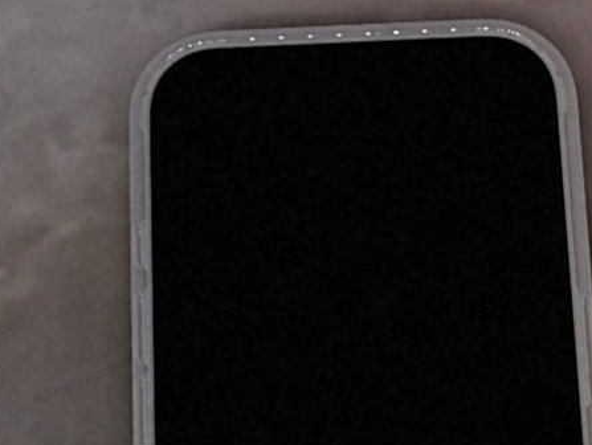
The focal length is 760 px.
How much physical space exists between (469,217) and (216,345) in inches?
1.85

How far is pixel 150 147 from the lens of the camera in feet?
0.44

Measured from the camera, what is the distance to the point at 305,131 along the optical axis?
132 millimetres

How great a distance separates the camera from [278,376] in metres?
0.12

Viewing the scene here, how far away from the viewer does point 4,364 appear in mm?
141

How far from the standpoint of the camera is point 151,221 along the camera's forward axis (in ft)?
0.43

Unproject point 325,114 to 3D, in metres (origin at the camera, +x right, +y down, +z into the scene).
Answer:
(0.005, -0.018, 0.133)

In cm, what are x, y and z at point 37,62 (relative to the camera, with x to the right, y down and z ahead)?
(-4.8, -2.9, 15.3)

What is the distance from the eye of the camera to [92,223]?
145 millimetres

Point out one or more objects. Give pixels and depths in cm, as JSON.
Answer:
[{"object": "black phone", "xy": [292, 412], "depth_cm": 12.2}]

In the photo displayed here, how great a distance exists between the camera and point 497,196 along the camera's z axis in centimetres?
12.7

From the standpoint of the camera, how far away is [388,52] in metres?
0.13

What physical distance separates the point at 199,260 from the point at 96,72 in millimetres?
46
